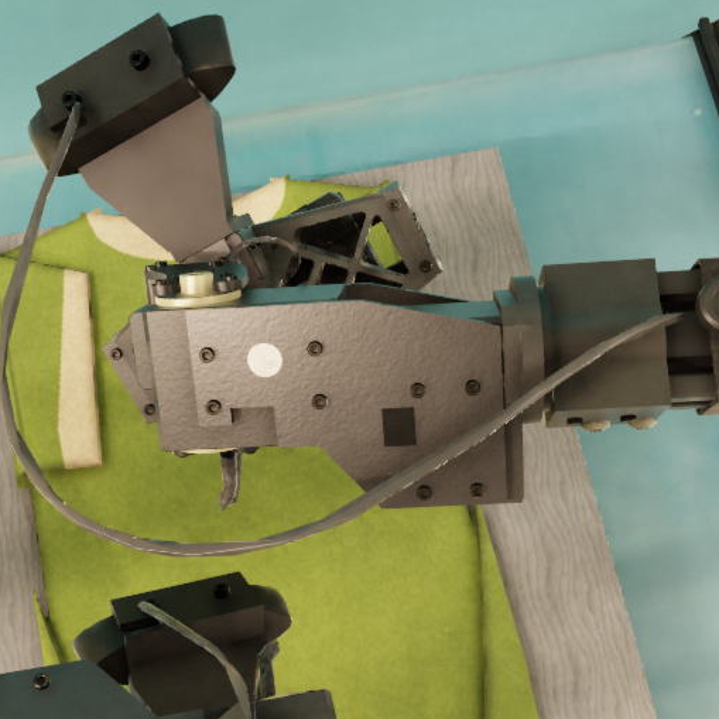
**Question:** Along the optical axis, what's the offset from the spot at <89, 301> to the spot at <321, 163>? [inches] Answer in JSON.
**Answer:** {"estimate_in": 6.2}

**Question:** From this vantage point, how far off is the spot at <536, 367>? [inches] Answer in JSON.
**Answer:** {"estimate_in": 10.1}

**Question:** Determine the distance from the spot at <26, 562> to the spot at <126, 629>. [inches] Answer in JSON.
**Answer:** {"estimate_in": 7.0}

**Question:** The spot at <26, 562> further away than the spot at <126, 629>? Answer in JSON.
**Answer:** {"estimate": true}

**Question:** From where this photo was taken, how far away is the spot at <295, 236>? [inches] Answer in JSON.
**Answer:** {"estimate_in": 15.0}

